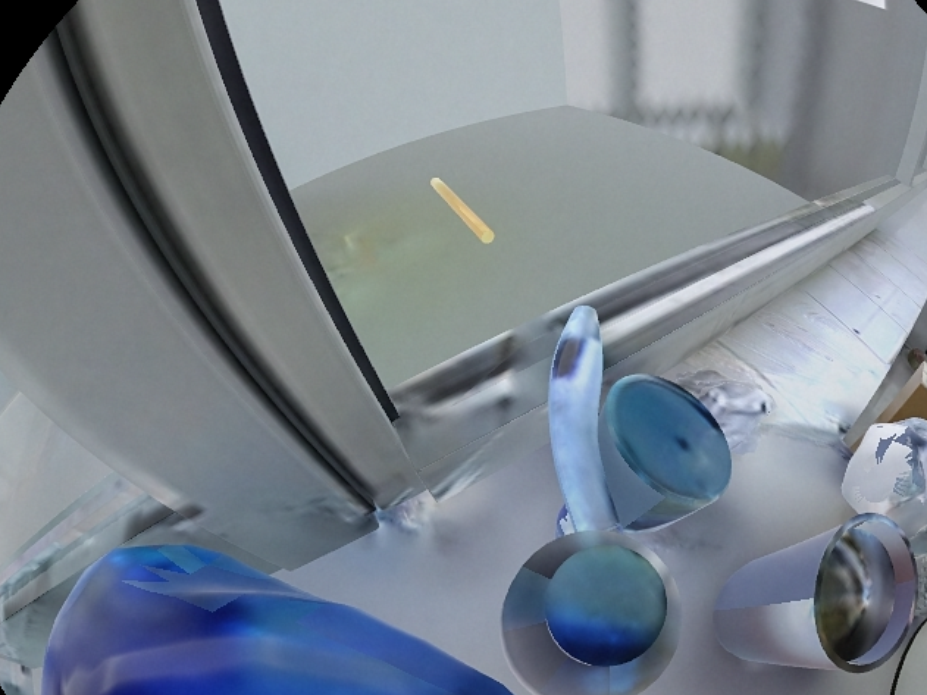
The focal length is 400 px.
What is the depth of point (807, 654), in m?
0.096
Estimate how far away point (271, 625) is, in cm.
11.3
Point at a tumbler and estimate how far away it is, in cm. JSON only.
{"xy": [796, 600], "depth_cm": 10.9}
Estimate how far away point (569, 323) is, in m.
0.253
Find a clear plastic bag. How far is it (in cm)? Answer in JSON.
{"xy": [896, 484], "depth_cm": 12.9}
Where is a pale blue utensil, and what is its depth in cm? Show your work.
Pixel: (586, 350)
Opposite edges: (549, 422), (597, 417)
Span in the image = √((597 - 549)² + (422 - 417)²) = 48 px
Physical span ≈ 2.8 cm
Distance from the camera = focal length · physical span / span in the image = 400 · 2.8 / 48 = 23.3 cm
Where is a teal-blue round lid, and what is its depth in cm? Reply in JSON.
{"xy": [648, 444], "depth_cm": 20.6}
